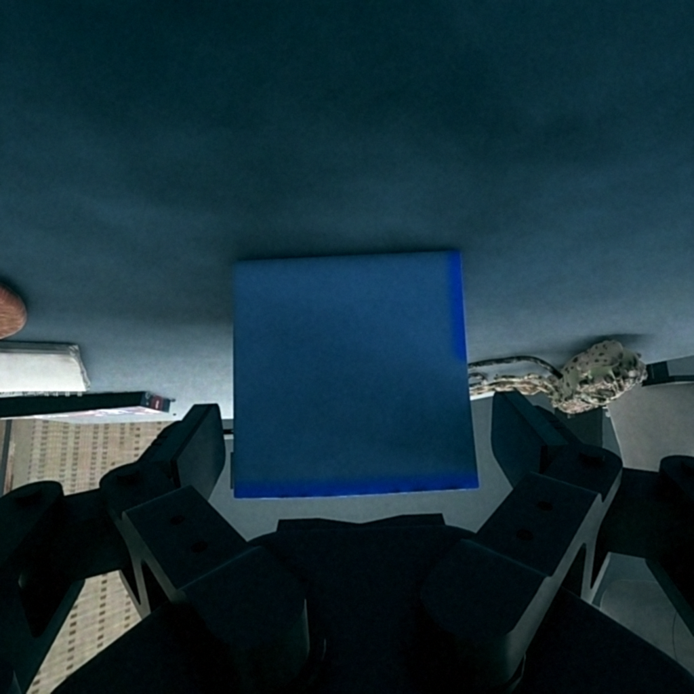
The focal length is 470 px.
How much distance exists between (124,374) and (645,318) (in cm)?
34.8

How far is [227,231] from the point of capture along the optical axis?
0.413 feet

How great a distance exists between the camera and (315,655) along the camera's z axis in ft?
0.194

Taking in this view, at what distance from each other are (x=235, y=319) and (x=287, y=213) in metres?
0.039

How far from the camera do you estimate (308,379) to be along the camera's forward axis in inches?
5.46

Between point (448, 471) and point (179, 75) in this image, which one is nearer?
point (179, 75)

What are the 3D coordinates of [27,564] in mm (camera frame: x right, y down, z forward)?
(-65, 44, 95)

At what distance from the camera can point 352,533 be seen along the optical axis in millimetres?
82

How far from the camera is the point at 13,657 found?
78mm

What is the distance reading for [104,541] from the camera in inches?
3.88

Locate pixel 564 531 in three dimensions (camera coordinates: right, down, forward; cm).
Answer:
(3.3, 2.8, 7.1)

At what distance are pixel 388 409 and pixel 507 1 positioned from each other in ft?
0.327

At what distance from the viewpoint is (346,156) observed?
3.74 inches

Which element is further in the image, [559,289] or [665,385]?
[665,385]

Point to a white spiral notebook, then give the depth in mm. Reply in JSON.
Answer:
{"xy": [32, 369], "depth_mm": 252}

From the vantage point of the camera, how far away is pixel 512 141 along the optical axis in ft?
0.305

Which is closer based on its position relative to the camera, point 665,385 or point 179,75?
point 179,75

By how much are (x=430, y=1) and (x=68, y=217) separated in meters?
0.096
